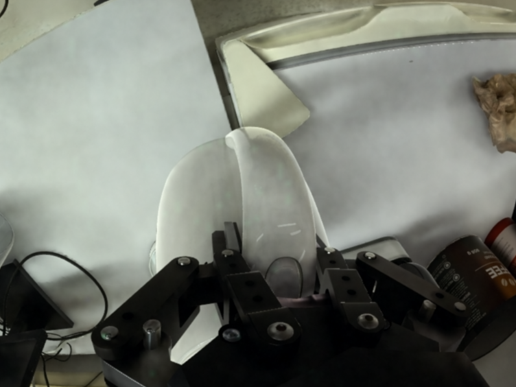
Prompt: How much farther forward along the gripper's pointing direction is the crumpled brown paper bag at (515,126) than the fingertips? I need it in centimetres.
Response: 9.6 centimetres

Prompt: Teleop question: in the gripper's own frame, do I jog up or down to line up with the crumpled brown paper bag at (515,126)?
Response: Up

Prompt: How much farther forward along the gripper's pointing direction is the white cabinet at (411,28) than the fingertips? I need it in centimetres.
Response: 14.1 centimetres

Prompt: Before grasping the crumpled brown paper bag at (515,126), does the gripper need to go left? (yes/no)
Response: No

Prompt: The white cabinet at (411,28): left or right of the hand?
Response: Right

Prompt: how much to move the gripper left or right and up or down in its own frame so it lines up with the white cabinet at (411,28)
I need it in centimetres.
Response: Right: 19.8 centimetres, up: 17.9 centimetres

